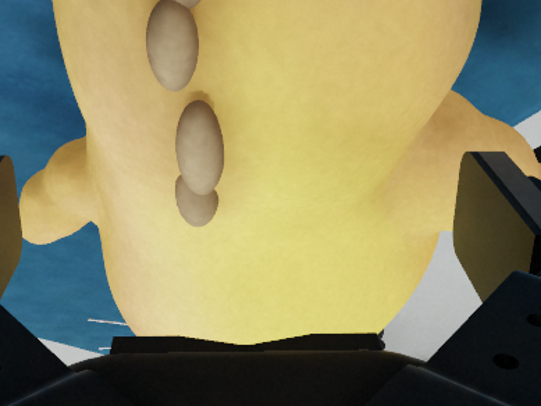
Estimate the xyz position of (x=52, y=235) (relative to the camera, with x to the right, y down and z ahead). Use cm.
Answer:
(-6.6, 1.0, 23.1)

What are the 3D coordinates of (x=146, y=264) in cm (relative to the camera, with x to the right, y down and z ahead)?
(-3.3, 1.7, 20.6)

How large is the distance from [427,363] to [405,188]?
126 mm

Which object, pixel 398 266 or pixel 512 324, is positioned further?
pixel 398 266

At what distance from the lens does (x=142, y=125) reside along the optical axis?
0.157m

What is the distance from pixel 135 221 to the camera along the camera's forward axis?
19.8 cm

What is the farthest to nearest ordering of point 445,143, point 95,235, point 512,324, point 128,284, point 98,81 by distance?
point 95,235
point 128,284
point 445,143
point 98,81
point 512,324

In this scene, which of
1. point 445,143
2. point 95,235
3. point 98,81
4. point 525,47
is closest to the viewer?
point 98,81

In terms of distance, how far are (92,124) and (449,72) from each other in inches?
3.14

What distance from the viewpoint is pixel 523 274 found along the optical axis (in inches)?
3.59

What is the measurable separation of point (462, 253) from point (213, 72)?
0.192 feet

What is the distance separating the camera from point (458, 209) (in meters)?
0.150

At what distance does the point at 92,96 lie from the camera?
0.537 ft

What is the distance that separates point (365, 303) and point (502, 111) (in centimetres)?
11.9

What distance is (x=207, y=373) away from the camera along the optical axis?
0.083 meters

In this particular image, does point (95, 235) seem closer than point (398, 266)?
No

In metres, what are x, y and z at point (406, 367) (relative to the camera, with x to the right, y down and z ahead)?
(0.012, 0.015, 0.071)

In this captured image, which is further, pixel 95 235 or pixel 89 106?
pixel 95 235

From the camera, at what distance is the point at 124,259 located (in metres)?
0.213

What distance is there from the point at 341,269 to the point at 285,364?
119mm

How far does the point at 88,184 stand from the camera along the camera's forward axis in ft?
0.705

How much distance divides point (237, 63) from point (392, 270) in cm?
9.5

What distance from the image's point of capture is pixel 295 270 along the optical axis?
19.9 cm
